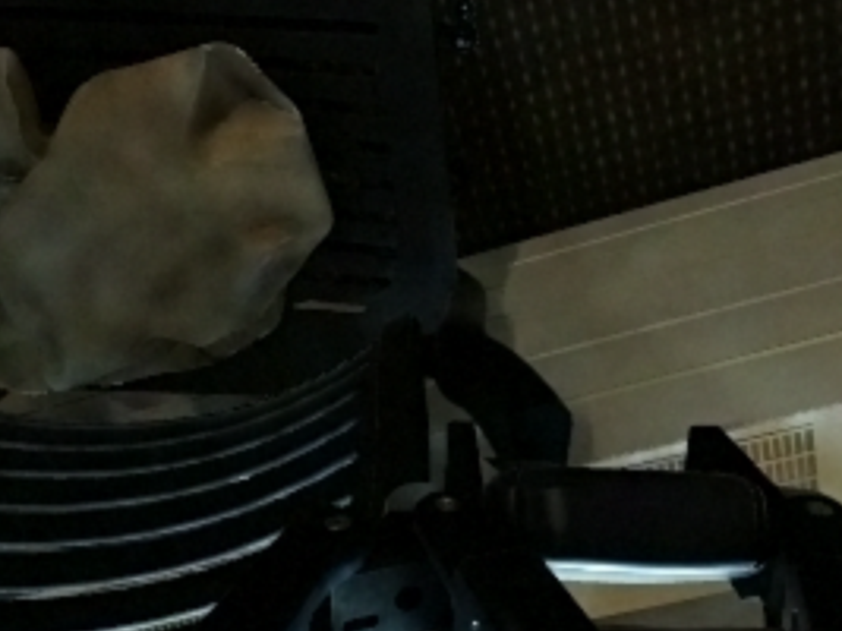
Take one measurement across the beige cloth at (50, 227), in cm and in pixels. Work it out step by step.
True size ≈ 22.1 cm
Edges: (17, 57), (82, 384)
Size in pixels = sqrt((82 - 17)^2 + (384 - 57)^2) = 333 px
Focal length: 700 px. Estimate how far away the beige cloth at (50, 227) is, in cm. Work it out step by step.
Depth = focal length * true size / size in pixels = 700 * 22.1 / 333 = 46.5 cm
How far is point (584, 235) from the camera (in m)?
0.768
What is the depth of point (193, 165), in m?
0.418
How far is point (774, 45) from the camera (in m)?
0.856
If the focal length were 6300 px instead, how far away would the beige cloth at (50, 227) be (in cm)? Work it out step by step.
Depth = focal length * true size / size in pixels = 6300 * 22.1 / 333 = 418.1 cm
